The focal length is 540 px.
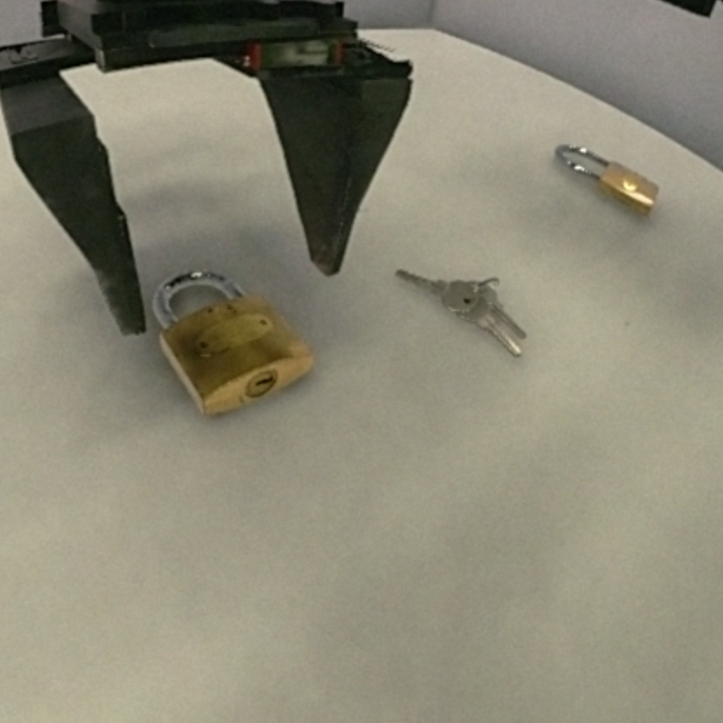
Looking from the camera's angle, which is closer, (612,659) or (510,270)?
(612,659)

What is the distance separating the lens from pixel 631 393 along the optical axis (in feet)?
0.82

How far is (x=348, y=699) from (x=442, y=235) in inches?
9.92

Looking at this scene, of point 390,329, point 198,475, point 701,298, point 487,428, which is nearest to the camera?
point 198,475

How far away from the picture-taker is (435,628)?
0.16 metres

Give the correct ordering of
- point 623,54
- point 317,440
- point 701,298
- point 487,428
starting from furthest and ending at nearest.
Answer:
point 623,54 > point 701,298 > point 487,428 > point 317,440

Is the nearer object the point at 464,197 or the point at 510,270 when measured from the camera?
the point at 510,270

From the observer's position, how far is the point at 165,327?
0.679ft

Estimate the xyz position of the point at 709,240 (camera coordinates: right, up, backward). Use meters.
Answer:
(0.322, 0.106, -0.416)

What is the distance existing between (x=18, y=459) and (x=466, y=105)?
1.700ft

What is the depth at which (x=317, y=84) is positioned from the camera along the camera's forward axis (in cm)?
17.1

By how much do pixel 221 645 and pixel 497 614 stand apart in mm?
89

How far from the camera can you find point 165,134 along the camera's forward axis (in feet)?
1.16

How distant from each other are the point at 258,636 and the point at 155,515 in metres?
0.05

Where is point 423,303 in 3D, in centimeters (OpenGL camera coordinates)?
(3.1, 2.8, -26.5)

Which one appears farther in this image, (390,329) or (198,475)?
(390,329)

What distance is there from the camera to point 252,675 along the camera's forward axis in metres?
0.14

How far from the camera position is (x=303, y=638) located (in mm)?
146

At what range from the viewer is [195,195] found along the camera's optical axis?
0.30 m

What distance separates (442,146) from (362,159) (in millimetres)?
269

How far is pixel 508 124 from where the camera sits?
1.623 ft

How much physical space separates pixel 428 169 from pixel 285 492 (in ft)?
0.92

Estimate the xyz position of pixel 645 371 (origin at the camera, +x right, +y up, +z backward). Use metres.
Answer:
(0.154, -0.005, -0.265)
